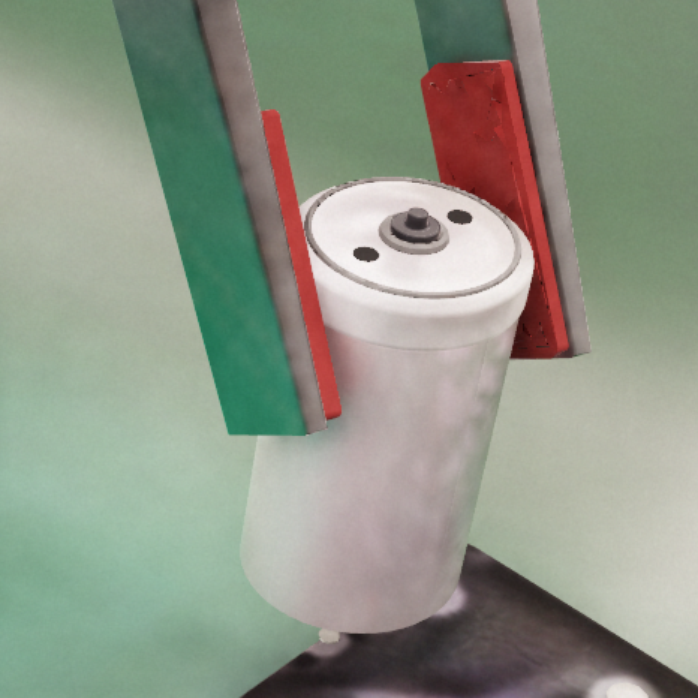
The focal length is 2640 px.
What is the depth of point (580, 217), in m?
0.56
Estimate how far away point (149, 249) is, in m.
0.53
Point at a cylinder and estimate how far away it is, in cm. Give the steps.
Pixel: (400, 375)
Edge pixels: (344, 631), (427, 180)
Span in pixels = √((427 − 344)² + (631 − 180)²) = 459 px
Real span ≈ 6.7 cm
Distance = focal length × real span / span in pixels = 2640 × 6.7 / 459 = 38.5 cm
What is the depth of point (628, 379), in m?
0.52
